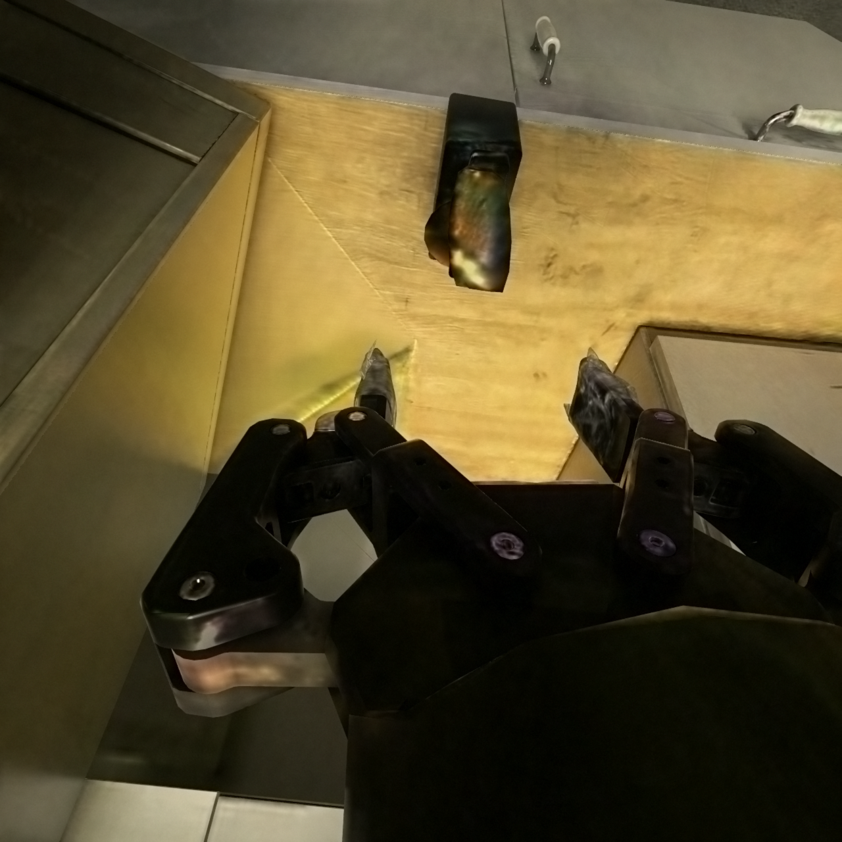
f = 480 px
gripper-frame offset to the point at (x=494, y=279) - Right 0.048 metres, down 0.015 metres, forward 0.213 metres
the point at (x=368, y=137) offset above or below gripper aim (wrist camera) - Up 0.081 metres
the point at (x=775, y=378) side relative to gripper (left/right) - Right
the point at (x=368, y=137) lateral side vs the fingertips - Left
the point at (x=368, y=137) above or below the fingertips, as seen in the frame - Above
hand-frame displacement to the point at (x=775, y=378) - Right 0.345 metres, down 0.126 metres, forward 0.251 metres
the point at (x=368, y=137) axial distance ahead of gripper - 0.327 metres
